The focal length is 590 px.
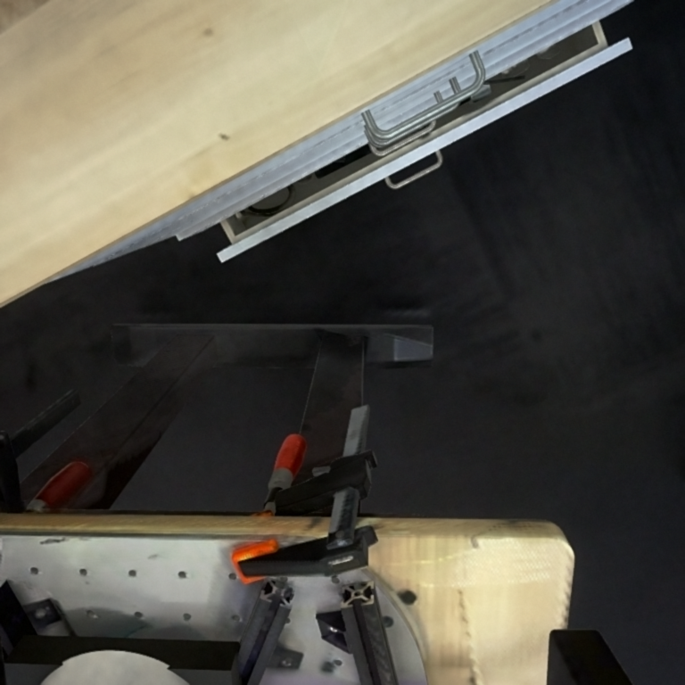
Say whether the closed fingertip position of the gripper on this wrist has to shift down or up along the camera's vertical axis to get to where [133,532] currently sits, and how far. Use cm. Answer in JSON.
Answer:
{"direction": "down", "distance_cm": 9.7}

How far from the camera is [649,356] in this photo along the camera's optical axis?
134.1 centimetres

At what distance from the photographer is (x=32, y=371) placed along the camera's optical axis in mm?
1428

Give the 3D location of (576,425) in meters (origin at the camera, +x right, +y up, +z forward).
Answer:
(0.556, -0.196, 1.400)

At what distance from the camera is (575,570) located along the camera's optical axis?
4.981ft

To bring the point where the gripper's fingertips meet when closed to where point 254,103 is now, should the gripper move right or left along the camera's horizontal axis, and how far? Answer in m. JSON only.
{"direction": "left", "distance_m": 0.050}

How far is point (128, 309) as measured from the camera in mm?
1369

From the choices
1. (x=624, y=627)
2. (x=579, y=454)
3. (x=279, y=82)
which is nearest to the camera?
(x=279, y=82)

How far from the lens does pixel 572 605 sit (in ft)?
5.086

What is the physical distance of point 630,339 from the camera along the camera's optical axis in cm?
133.2

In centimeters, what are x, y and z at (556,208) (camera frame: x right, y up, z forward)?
(45.5, 28.6, 125.6)

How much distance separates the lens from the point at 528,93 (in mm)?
960

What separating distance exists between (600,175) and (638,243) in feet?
0.560

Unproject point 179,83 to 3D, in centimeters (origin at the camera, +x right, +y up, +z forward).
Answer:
(-11.1, 17.7, 40.2)

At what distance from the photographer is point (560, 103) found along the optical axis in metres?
1.195

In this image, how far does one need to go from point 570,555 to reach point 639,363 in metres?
1.037

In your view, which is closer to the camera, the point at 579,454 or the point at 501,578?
the point at 501,578

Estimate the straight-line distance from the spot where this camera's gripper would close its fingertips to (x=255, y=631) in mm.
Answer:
377

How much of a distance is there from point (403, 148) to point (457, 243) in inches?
13.26

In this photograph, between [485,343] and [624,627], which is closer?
[485,343]

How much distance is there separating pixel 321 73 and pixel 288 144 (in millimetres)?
51

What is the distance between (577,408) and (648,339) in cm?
22.0

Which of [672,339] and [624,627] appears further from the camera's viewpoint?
[624,627]

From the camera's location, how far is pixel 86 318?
4.532ft

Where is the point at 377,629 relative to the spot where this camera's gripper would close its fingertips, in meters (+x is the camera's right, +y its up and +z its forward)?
(0.036, -0.159, 0.328)

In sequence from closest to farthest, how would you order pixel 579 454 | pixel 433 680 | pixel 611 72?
1. pixel 433 680
2. pixel 611 72
3. pixel 579 454

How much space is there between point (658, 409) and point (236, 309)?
3.317 feet
